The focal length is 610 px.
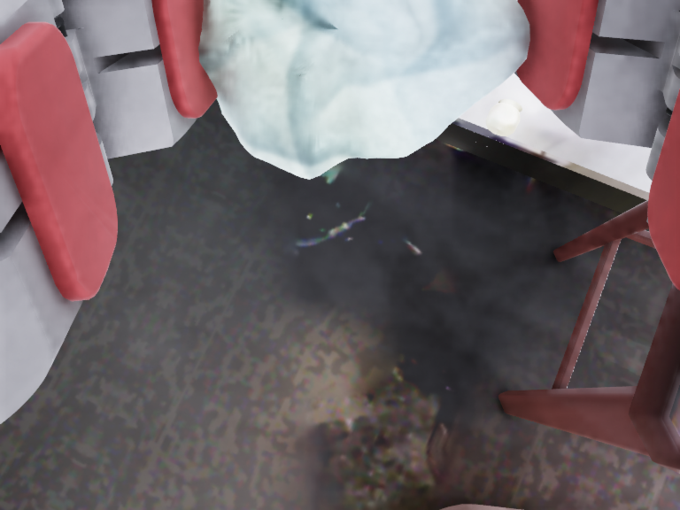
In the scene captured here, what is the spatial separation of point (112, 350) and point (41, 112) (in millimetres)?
984

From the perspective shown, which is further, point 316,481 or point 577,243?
point 316,481

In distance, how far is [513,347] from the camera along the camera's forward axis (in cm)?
96.2

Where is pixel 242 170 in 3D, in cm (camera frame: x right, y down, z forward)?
(-16.4, -14.2, 102.7)

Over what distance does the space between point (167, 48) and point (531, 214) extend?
3.145 ft

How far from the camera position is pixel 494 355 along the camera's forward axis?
0.961 m

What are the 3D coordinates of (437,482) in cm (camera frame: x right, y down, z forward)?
(14.8, 34.6, 92.7)

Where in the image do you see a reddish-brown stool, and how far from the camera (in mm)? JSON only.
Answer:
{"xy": [609, 411], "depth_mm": 554}

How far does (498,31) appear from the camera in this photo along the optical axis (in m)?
0.119

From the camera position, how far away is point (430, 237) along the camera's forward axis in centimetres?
99.8

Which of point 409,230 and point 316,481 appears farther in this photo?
point 409,230

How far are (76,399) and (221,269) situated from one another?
0.995 ft

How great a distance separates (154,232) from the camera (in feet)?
3.315

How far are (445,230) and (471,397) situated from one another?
267 millimetres

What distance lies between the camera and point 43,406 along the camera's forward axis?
0.961 meters

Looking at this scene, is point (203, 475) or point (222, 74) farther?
point (203, 475)

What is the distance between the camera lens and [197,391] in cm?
96.0

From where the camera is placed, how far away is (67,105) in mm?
72
